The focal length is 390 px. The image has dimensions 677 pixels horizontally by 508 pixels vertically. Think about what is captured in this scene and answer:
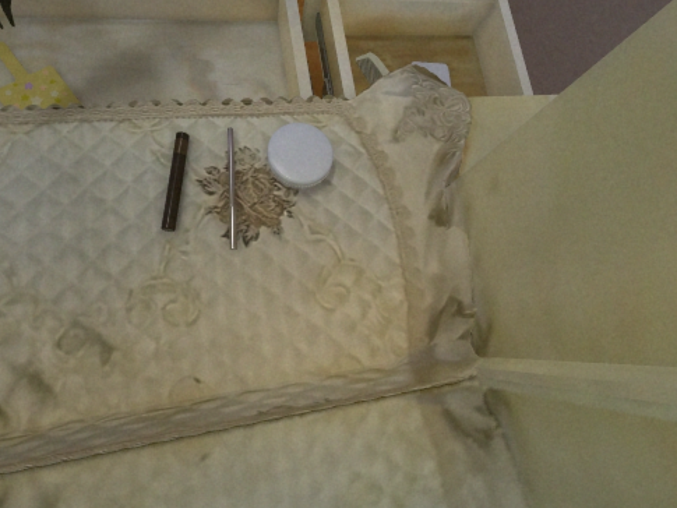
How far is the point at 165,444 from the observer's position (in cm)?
29.9

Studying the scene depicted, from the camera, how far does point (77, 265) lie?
0.405 m

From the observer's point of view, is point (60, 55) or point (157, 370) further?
point (60, 55)

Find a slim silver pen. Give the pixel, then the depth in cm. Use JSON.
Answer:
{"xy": [235, 235], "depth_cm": 43.8}

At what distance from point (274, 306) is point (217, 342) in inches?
2.84

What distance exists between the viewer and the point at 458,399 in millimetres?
296

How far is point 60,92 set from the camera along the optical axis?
0.576m

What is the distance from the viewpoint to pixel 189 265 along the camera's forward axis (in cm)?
42.8

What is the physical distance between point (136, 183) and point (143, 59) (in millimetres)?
306

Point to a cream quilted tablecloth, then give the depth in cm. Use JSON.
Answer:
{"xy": [16, 203], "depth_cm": 40.7}

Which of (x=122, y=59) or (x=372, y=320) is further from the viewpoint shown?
(x=122, y=59)

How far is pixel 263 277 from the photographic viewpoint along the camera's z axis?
17.38 inches

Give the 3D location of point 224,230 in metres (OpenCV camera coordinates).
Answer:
(-0.131, -0.026, 0.444)

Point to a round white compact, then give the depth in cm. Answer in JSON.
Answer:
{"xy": [295, 144], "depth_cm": 45.3}

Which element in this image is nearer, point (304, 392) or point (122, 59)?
point (304, 392)

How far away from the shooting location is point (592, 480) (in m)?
0.136

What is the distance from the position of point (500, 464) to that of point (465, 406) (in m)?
0.111

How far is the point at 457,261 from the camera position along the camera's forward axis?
0.464 meters

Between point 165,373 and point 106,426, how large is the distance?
6.7 centimetres

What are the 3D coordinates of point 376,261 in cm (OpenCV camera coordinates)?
(4.6, 1.0, 47.3)
